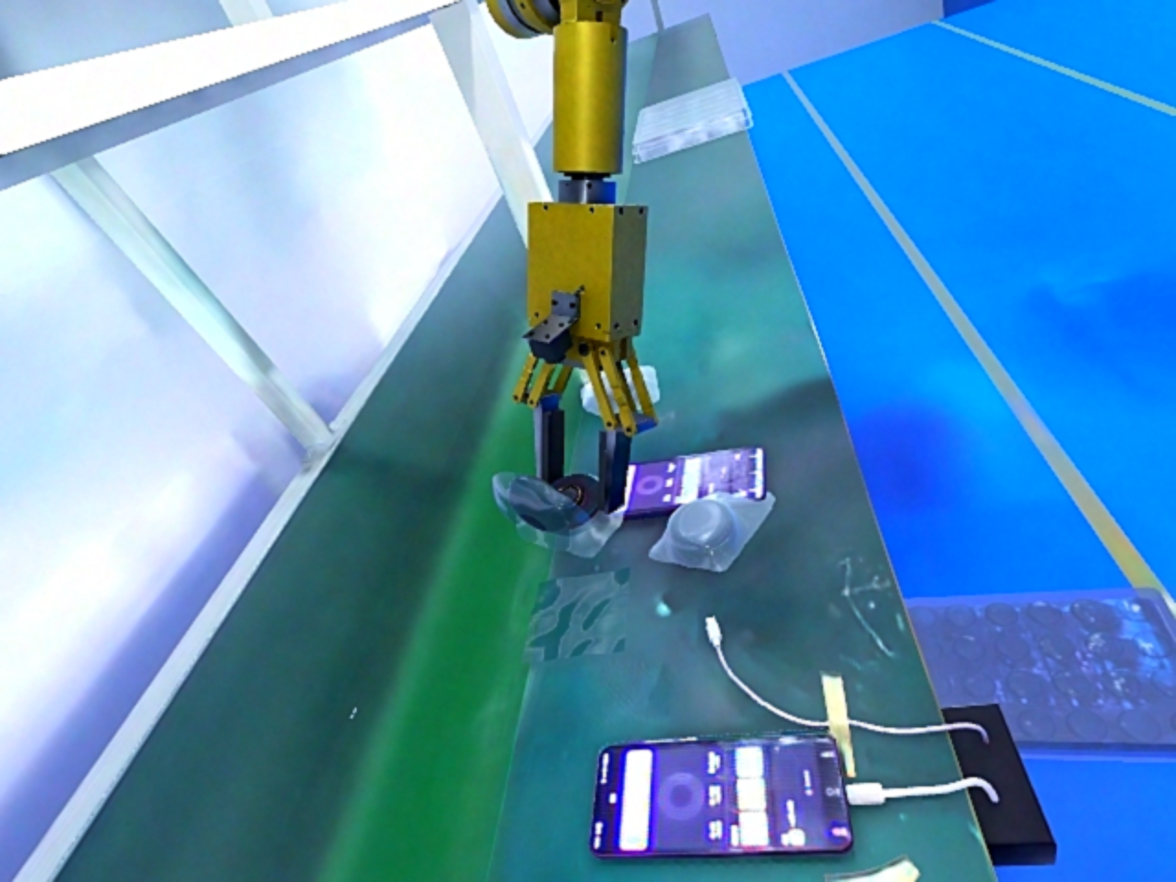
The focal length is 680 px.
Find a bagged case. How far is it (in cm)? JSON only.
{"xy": [712, 544], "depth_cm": 56.6}
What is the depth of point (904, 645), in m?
0.466
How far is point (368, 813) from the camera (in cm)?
50.0
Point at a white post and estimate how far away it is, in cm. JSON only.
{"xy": [460, 21], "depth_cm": 65.1}
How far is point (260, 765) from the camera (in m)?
0.569
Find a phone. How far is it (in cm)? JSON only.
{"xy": [715, 802], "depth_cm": 41.8}
